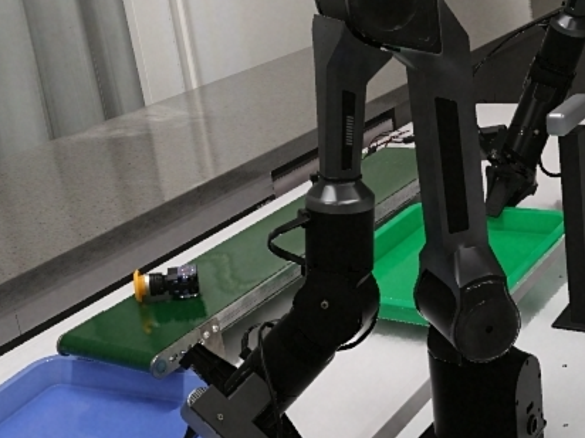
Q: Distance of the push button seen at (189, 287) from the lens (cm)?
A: 111 centimetres
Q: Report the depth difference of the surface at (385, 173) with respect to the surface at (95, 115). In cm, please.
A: -67 centimetres
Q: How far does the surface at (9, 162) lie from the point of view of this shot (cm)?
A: 184 centimetres
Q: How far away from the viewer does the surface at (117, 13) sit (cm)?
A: 218 centimetres
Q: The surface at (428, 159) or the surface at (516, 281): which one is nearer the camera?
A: The surface at (428, 159)
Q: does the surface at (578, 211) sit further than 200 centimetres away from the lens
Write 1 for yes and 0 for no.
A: 0
